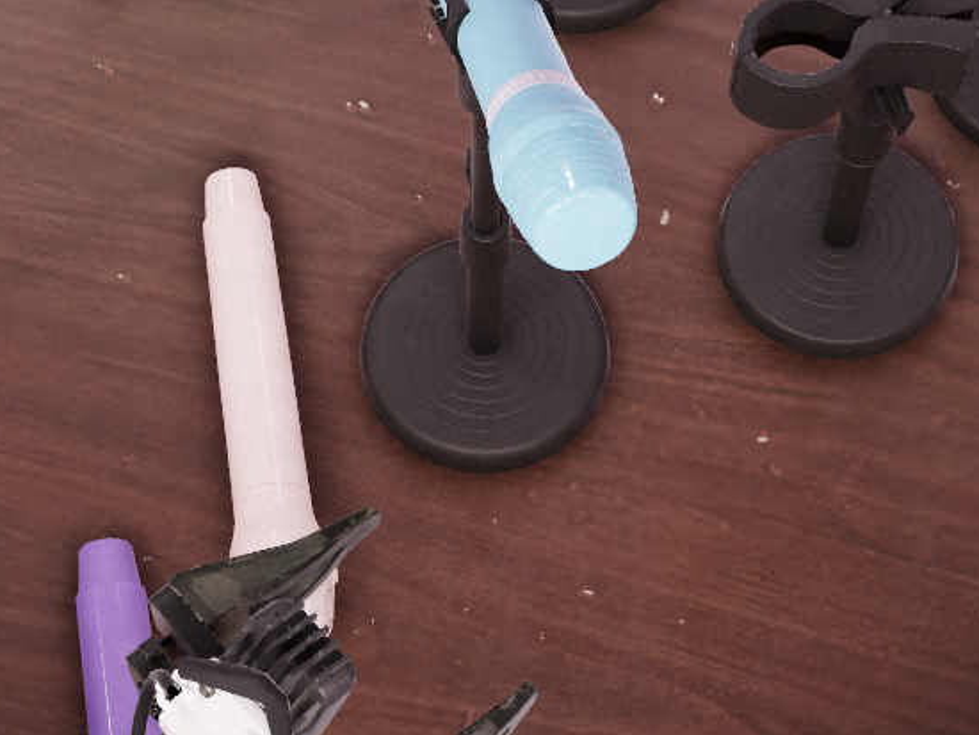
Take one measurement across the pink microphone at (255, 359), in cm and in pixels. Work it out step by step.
Physical span ≈ 3.3 cm
Edges: (217, 363), (289, 357)
Span in pixels = sqrt((289 - 217)^2 + (363 - 357)^2) = 72 px
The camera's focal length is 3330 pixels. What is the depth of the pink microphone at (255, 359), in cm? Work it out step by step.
Distance = focal length * physical span / span in pixels = 3330 * 3.3 / 72 = 152.6 cm
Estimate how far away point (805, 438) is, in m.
1.516
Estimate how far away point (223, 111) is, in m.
1.593
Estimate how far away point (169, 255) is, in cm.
156.5
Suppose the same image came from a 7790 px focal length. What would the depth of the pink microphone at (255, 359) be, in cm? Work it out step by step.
Distance = focal length * physical span / span in pixels = 7790 * 3.3 / 72 = 357.0 cm
